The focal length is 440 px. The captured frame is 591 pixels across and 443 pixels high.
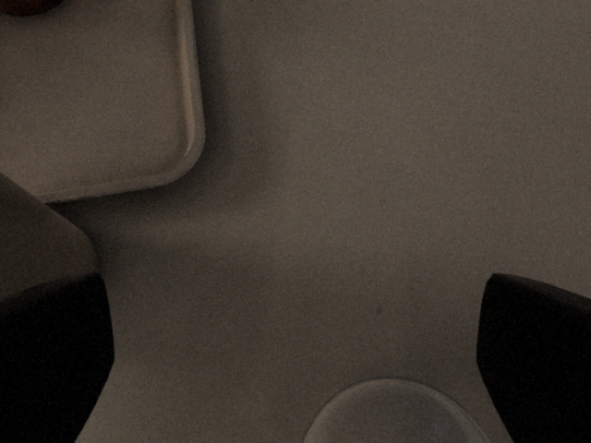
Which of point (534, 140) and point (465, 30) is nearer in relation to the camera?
point (534, 140)

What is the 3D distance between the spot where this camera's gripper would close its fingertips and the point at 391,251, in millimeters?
148

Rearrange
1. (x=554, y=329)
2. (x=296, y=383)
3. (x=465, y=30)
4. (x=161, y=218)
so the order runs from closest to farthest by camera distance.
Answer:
(x=554, y=329), (x=296, y=383), (x=161, y=218), (x=465, y=30)

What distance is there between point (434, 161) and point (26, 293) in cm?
21.5

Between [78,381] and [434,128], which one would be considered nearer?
[78,381]

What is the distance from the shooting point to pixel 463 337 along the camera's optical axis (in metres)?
0.216

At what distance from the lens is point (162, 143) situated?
0.252 m

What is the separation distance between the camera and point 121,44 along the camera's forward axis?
27.4 cm

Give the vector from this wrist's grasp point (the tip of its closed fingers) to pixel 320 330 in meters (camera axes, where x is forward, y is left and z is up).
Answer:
(0.129, -0.013, -0.035)

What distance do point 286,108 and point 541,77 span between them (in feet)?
0.489

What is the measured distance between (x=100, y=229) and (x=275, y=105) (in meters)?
0.122

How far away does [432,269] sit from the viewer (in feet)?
0.743

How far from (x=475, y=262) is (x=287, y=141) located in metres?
0.121

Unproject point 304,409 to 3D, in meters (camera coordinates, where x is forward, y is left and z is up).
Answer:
(0.211, -0.004, -0.090)

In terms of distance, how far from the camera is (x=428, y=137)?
9.77 inches

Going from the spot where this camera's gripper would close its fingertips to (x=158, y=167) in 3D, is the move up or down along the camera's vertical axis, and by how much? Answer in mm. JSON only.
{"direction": "up", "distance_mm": 50}

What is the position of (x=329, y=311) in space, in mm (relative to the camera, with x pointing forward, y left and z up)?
(223, -17, -46)

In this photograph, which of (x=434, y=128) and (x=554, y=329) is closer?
(x=554, y=329)

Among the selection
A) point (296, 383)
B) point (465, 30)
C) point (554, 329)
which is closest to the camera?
point (554, 329)

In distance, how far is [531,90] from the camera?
9.96 inches

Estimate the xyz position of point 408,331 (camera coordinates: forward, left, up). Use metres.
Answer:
(0.218, -0.056, -0.055)

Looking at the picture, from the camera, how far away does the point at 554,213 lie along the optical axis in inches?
9.12

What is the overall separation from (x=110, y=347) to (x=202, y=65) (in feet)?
0.715

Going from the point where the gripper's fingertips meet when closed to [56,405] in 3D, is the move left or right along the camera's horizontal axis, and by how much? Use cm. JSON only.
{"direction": "left", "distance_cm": 3.9}

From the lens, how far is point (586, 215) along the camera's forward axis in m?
0.230

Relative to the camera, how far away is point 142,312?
0.748 feet
